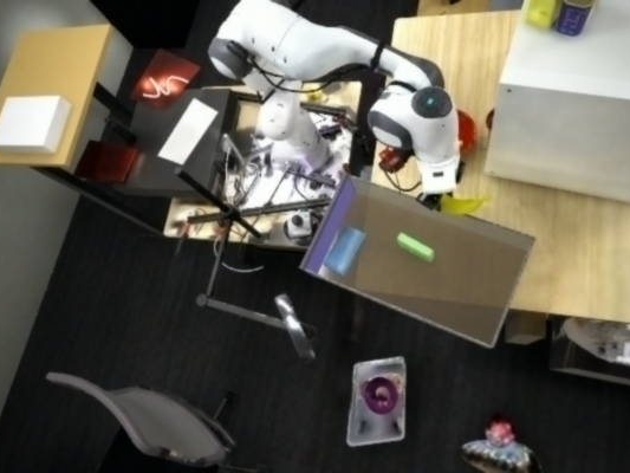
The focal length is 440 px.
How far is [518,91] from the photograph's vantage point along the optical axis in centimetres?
85.7

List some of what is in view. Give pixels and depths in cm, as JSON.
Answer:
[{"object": "office chair", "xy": [144, 420], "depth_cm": 146.1}, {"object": "large translucent bin", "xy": [430, 291], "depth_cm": 117.4}, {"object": "blue block", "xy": [338, 260], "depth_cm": 124.7}, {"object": "red rectangular slab", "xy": [174, 63], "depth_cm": 183.3}, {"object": "white box", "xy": [24, 117], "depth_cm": 159.0}, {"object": "dark red slab", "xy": [98, 166], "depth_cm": 175.2}]

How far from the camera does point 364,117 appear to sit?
8.421 ft

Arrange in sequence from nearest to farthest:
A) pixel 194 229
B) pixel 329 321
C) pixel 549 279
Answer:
pixel 549 279 < pixel 194 229 < pixel 329 321

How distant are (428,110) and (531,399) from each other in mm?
1660

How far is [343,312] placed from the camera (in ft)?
7.45

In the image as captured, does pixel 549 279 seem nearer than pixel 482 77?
Yes

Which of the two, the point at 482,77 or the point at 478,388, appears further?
the point at 478,388

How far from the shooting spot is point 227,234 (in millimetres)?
1388

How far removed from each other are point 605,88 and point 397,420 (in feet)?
5.39

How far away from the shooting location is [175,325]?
2509mm

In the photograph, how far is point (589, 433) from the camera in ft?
6.06

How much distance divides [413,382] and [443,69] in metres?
1.40

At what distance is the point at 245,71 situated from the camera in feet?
3.22

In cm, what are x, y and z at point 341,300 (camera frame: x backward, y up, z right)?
(-229.2, -33.2, 13.3)

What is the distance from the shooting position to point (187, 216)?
1.69 metres

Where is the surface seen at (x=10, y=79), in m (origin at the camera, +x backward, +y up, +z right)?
(-1.767, 0.624, -1.216)

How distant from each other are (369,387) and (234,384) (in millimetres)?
749
